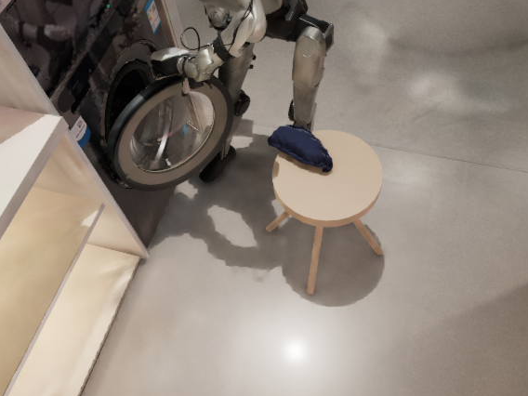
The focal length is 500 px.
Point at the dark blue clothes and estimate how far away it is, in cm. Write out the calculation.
Pixel: (295, 142)
Edge pixels: (275, 130), (332, 161)
Apparent span = √((332 - 275)² + (161 - 130)²) = 65 px
True span ≈ 20.5 cm
Distance = focal length × true span / apparent span = 500 × 20.5 / 65 = 157.7 cm
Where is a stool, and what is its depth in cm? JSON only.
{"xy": [350, 170], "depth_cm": 152.3}
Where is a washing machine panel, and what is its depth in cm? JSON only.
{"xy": [64, 101], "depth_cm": 128.1}
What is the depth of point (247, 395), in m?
1.670
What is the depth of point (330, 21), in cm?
252.4
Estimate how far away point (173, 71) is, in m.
1.328
